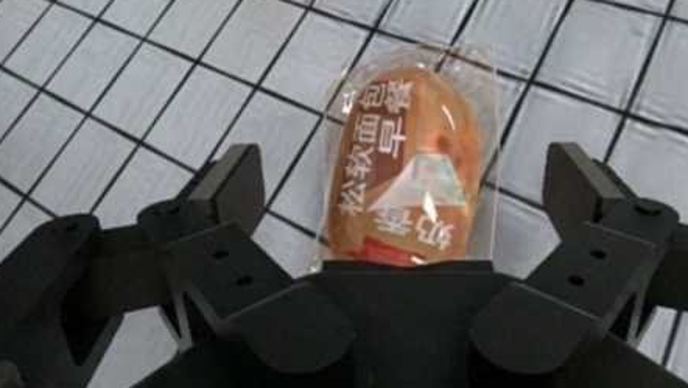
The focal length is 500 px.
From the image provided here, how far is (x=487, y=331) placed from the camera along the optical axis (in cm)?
6.2

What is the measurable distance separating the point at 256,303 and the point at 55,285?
4.1cm

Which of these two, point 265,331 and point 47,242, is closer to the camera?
point 265,331

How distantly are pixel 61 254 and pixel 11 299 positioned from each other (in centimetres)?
1.2

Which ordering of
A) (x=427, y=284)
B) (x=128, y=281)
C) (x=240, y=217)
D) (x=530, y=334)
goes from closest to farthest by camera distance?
1. (x=530, y=334)
2. (x=427, y=284)
3. (x=128, y=281)
4. (x=240, y=217)

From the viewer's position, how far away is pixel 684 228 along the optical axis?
0.101 meters

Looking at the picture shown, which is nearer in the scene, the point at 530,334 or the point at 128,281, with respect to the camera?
the point at 530,334

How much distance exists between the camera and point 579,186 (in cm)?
11.6

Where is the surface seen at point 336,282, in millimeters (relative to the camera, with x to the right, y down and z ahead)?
(-1, 15, 86)

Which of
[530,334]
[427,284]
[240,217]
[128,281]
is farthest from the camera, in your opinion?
[240,217]

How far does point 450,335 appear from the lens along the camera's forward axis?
2.89 inches

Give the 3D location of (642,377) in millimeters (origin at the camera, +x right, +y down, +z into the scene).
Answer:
(39, 24, 64)

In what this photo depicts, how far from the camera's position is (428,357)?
0.070 m

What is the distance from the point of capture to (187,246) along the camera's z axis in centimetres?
8.8

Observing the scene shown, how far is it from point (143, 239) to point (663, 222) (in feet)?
0.342

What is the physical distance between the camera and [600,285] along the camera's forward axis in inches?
2.81

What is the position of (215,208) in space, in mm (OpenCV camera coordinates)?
(-29, 3, 117)

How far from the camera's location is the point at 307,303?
0.069 meters

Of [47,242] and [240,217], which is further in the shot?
[240,217]

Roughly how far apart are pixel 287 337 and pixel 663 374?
0.163ft

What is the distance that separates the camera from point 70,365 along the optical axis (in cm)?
9.6

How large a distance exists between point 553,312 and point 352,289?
0.033 meters
